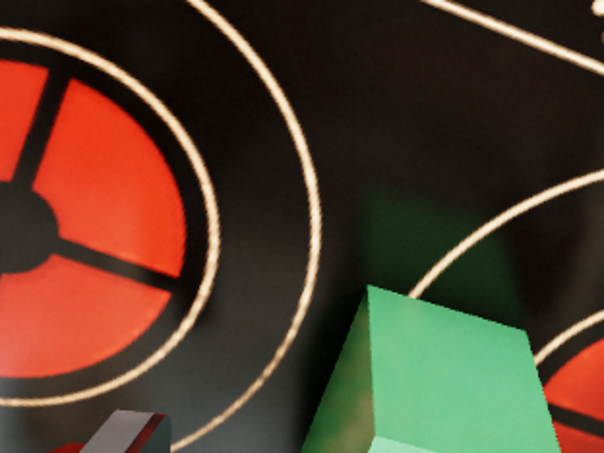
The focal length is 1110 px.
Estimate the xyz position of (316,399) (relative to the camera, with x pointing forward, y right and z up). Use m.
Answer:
(0.181, 0.002, -0.028)

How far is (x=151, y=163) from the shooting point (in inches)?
6.43

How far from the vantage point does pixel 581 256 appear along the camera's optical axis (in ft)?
0.552

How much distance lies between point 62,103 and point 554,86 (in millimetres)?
70

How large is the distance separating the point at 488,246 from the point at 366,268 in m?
0.019

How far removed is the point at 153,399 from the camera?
0.181 meters

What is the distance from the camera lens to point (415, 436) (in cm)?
14.0

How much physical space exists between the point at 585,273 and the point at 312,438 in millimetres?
50

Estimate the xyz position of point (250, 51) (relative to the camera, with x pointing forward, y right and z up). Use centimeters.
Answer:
(15.5, -0.7, 2.4)

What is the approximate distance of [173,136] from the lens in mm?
161

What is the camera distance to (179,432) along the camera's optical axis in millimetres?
184

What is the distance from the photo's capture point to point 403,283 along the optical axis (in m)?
0.171

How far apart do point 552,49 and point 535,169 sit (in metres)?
0.019

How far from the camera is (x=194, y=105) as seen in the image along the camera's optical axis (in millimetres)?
159

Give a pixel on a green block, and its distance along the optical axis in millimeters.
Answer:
[448,430], 143 millimeters
